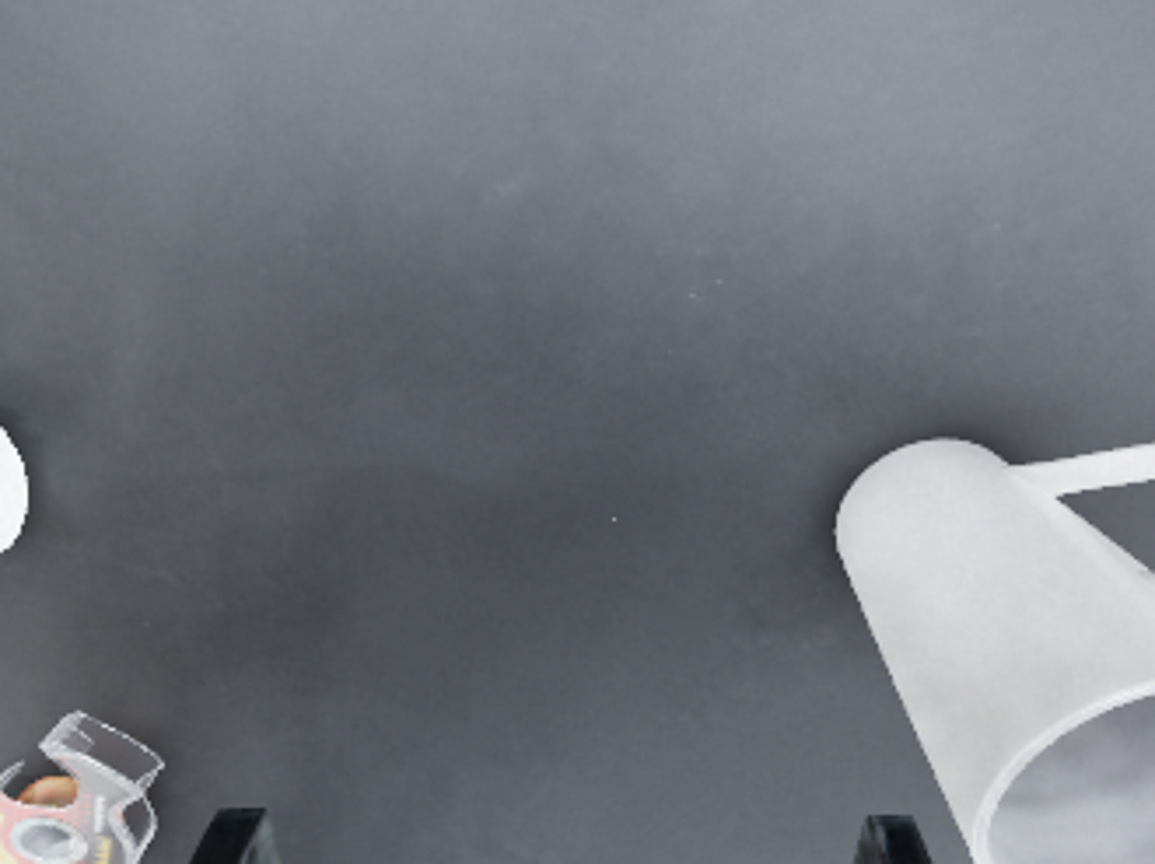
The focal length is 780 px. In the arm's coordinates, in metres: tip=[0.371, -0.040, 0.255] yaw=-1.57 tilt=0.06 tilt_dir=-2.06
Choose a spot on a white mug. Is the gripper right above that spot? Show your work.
White mug: at (1128, 708)
Where the gripper would land: (563, 400)
Offset right in the picture ≈ 0.169 m
Offset up in the picture ≈ -0.071 m
Picture right, in the arm's axes = (cos(yaw), sin(yaw)) = (cos(-1.57), sin(-1.57)) = (0.001, -1.000)
Picture up, in the arm's axes = (-sin(yaw), cos(yaw)) = (1.000, 0.001)
Move = offset right · picture right + offset up · picture up = 0.169 · (0.001, -1.000) + (-0.071) · (1.000, 0.001) = (-0.071, -0.169) m
New position = tip + move = (0.371, -0.040) + (-0.071, -0.169) = (0.300, -0.209) m
Distance to move = √((-0.071)² + (-0.169)²) = 0.183 m
Lined up (within 0.02 m)? 0.183 ≥ 0.02, so no
